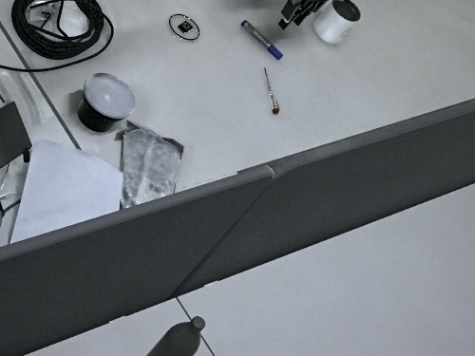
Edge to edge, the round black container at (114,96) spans 0.1 meters.
